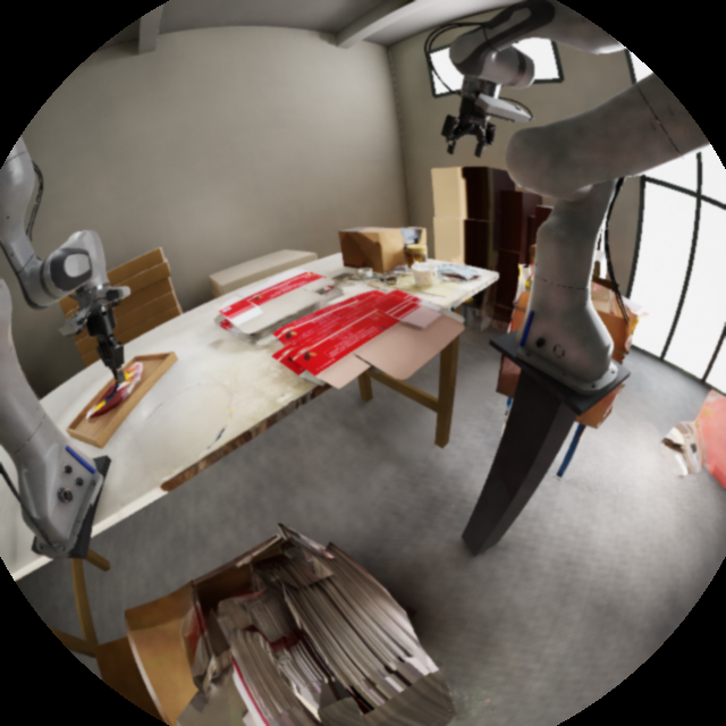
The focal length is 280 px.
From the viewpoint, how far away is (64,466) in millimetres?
240

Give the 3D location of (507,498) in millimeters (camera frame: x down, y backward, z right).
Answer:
(365, -634, 389)

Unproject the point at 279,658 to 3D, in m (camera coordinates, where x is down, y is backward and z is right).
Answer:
(0.379, -0.209, -0.107)

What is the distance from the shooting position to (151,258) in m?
1.34

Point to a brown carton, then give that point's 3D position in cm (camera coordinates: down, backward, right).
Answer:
(373, 251), at (-39.5, -94.9, 3.8)

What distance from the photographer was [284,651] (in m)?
0.23

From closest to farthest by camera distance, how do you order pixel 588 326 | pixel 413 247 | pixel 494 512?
1. pixel 588 326
2. pixel 494 512
3. pixel 413 247

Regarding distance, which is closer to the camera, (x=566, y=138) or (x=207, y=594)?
(x=566, y=138)

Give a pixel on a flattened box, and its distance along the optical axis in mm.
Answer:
(250,309), 717 mm

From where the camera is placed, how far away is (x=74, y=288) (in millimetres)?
326

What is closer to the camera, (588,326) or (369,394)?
(588,326)

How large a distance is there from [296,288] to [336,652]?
85.2cm

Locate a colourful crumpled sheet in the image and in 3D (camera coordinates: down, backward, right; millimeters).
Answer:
[102, 408], at (107, -456, -606)

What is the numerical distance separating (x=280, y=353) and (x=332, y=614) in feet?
1.55

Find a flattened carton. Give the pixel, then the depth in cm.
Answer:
(407, 340), 53.9 cm

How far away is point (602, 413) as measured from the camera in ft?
2.42

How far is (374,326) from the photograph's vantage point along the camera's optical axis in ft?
1.89

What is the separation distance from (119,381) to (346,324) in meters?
0.55

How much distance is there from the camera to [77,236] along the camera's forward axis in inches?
12.68

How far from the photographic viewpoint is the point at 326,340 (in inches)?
21.32

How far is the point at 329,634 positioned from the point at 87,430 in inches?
25.21
